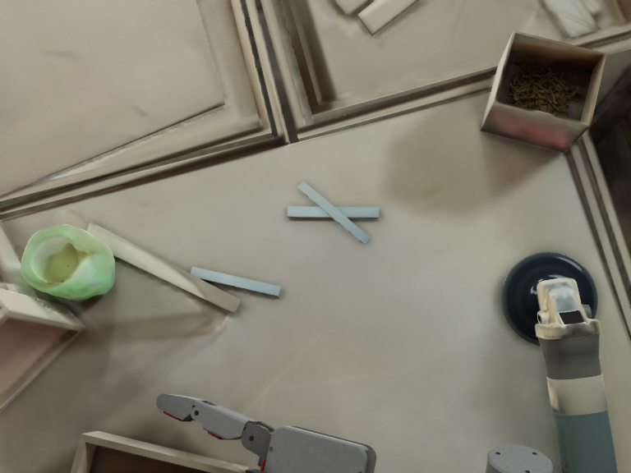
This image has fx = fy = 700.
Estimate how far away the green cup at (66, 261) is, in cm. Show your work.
Physical size ≈ 11.2 cm
Endpoints: (25, 248), (114, 277)
Size in the image = sqrt((114 - 25)^2 + (277 - 248)^2) = 94 px
Depth = focal length * physical size / size in the image = 700 * 11.2 / 94 = 83.4 cm
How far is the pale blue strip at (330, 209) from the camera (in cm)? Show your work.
Physical size ≈ 12.0 cm
Endpoints: (300, 184), (368, 241)
Size in the image = sqrt((368 - 300)^2 + (241 - 184)^2) = 89 px
Depth = focal length * physical size / size in the image = 700 * 12.0 / 89 = 94.4 cm
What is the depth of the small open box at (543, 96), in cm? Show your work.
Physical size ≈ 13.7 cm
Endpoints: (531, 144), (558, 41)
Size in the image = sqrt((558 - 531)^2 + (144 - 41)^2) = 106 px
Depth = focal length * physical size / size in the image = 700 * 13.7 / 106 = 90.5 cm
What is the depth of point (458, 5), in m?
1.017
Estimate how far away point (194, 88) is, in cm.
101.6
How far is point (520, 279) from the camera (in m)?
0.887
